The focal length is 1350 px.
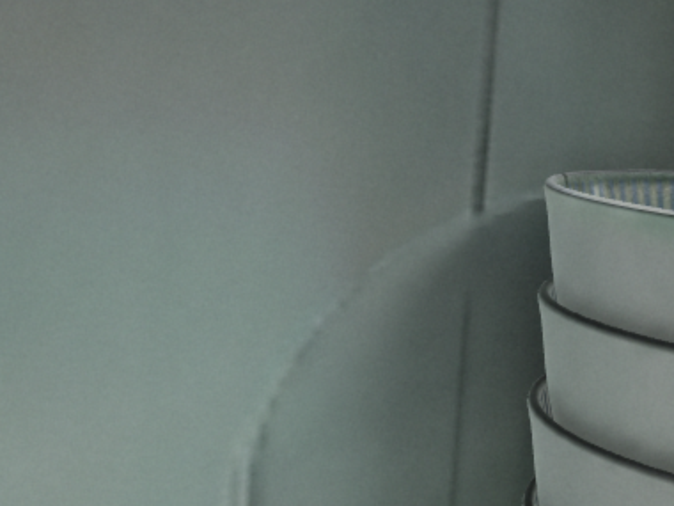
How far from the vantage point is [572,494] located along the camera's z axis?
0.986ft

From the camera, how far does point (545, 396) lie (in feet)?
1.143

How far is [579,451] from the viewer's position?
0.293 metres

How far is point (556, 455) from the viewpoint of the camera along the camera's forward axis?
12.05 inches

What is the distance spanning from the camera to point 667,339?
27.5 centimetres

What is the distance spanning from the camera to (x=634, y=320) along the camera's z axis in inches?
11.09

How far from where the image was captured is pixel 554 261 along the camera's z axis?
0.320 metres
